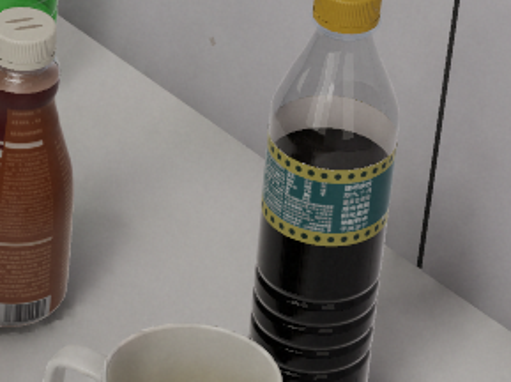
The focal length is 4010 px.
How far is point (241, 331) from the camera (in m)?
1.99
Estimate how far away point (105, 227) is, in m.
2.04
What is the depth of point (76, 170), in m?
2.08
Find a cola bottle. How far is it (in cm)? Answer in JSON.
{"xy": [296, 282], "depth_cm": 187.2}
